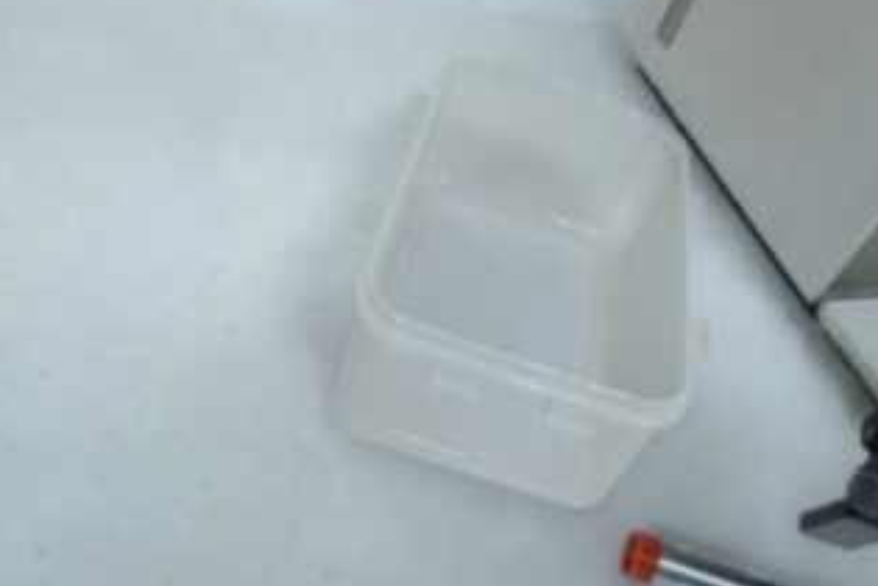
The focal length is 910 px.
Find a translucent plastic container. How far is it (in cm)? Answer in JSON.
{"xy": [589, 339], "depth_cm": 41.4}
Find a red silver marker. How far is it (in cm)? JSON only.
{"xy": [712, 579], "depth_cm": 32.8}
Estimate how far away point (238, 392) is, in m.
0.338
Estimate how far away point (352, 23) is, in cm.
55.0
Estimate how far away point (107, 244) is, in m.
0.368
